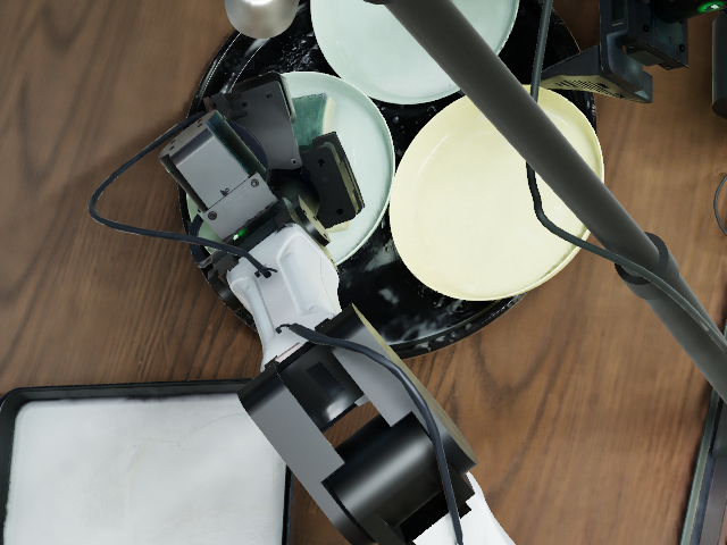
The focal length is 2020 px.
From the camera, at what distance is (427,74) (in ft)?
5.49

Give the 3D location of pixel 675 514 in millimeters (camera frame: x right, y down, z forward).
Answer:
(234, 182, 1510)

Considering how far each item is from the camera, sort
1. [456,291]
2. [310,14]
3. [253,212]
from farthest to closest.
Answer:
[310,14]
[456,291]
[253,212]

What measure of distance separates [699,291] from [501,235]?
16.2cm

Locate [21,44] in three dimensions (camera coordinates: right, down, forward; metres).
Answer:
(-0.310, -0.206, 1.824)

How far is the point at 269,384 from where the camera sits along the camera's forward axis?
1.22m

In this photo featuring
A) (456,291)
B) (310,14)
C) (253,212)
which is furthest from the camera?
(310,14)

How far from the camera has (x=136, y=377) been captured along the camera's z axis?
5.545ft

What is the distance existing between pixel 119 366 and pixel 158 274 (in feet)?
0.28

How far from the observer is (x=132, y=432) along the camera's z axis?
165.6 cm

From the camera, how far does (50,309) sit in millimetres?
1736

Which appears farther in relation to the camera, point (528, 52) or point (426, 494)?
point (528, 52)

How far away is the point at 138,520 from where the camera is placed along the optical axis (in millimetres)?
1632

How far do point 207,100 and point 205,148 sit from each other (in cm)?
11.0

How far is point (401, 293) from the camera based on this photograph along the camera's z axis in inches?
64.17

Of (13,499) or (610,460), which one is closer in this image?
(610,460)

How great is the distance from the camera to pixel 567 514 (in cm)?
153.7

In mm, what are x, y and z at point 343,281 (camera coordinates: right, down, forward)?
(-16, 7, 1650)

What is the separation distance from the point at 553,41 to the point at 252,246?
1.202 ft

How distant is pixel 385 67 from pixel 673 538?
1.523 feet

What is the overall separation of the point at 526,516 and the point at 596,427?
0.09 meters

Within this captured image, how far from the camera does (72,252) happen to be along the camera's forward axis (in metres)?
1.75
